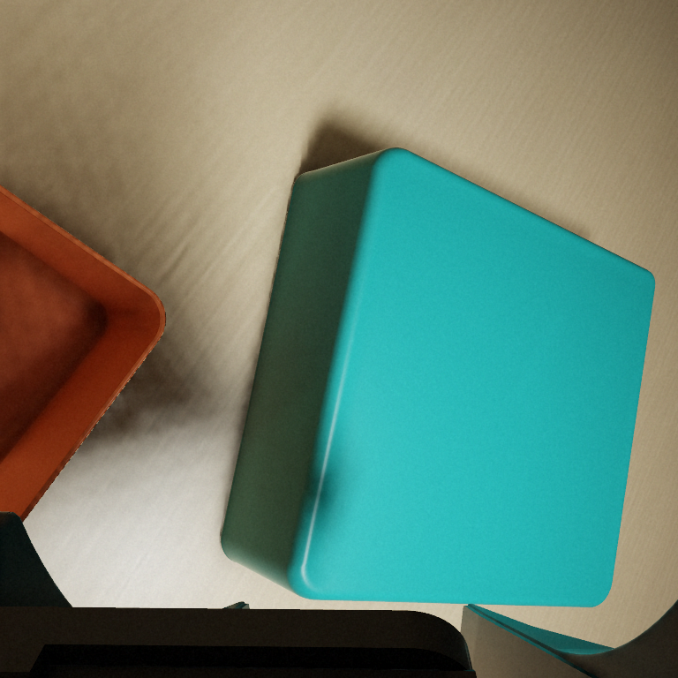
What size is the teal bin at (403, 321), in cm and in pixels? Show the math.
Actual size: about 17.8 cm
Edge pixels: (407, 602), (492, 192)
Size in pixels = sqrt((492 - 407)^2 + (602 - 192)^2) = 419 px
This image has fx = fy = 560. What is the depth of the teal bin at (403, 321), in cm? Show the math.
Distance from the camera = focal length * actual size / size in pixels = 560 * 17.8 / 419 = 23.8 cm
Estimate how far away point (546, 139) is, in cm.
36.6
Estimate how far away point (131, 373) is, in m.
0.177
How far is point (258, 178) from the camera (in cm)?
27.0
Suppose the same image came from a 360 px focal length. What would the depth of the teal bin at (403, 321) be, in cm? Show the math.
Distance from the camera = focal length * actual size / size in pixels = 360 * 17.8 / 419 = 15.3 cm
